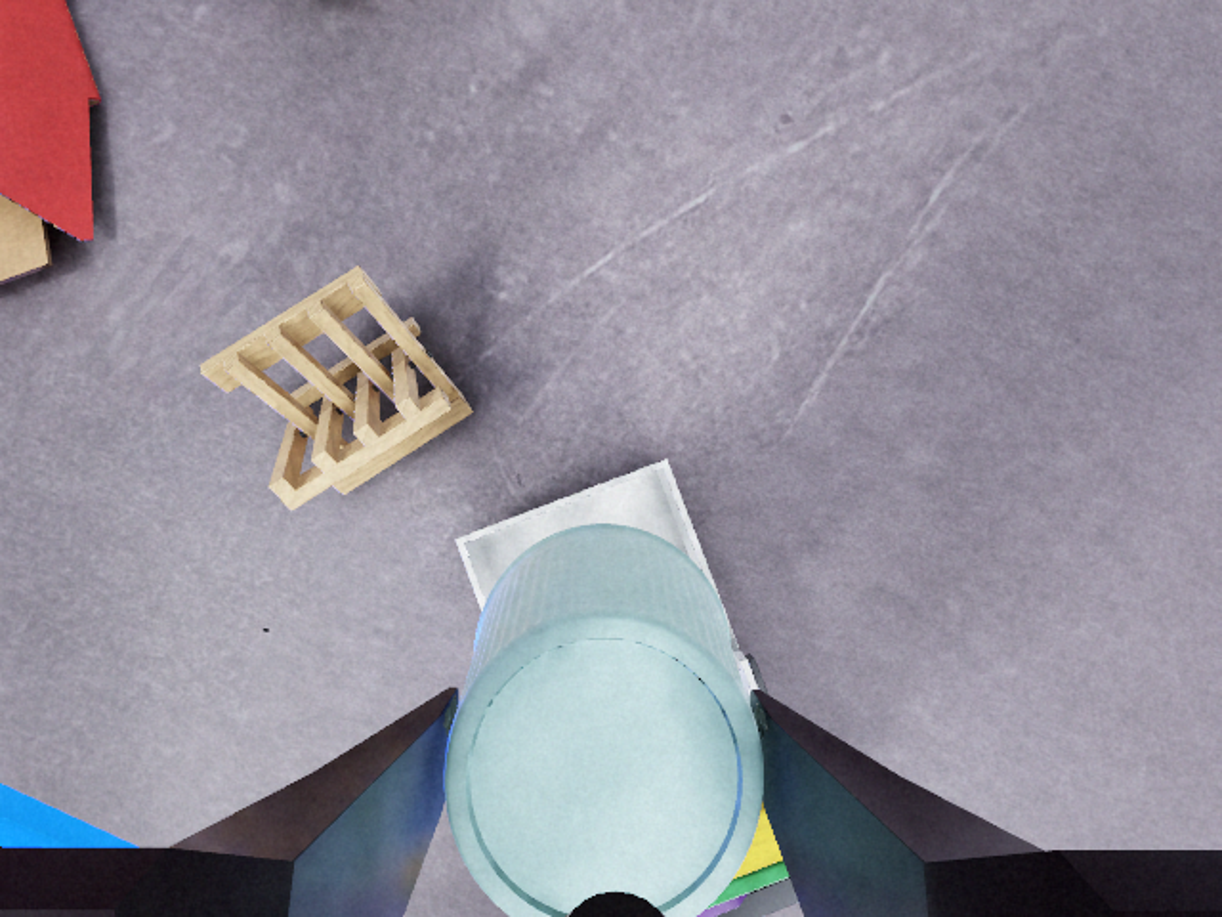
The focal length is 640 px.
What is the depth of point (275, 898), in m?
0.068
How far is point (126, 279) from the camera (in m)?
0.337
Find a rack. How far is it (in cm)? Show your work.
Pixel: (373, 377)
Endpoints: (284, 311), (383, 468)
Span in pixels = sqrt((383 - 284)^2 + (468 - 311)^2) = 186 px
Real span ≈ 9.0 cm
Depth = focal length * real span / span in pixels = 640 * 9.0 / 186 = 31.0 cm
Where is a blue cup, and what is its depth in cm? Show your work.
Pixel: (611, 673)
Endpoints: (454, 720), (753, 720)
Span in pixels = 753 - 454 = 299 px
Real span ≈ 5.1 cm
Depth = focal length * real span / span in pixels = 640 * 5.1 / 299 = 10.9 cm
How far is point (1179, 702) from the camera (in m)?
0.333
